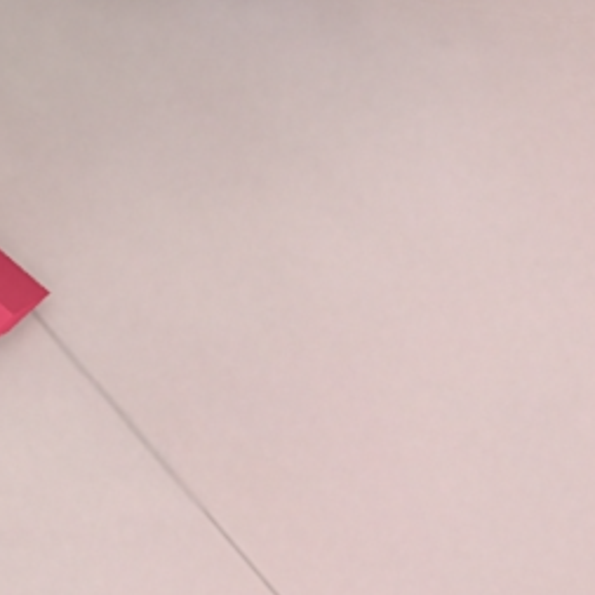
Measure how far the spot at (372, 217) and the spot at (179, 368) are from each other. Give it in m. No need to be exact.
0.13 m
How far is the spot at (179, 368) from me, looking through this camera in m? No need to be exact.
0.70 m
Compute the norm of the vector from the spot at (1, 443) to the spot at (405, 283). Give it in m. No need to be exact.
0.22 m
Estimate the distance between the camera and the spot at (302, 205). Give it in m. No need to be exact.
0.75 m
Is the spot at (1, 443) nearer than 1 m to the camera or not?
yes
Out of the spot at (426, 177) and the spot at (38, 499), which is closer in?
the spot at (38, 499)
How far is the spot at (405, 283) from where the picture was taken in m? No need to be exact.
0.75 m
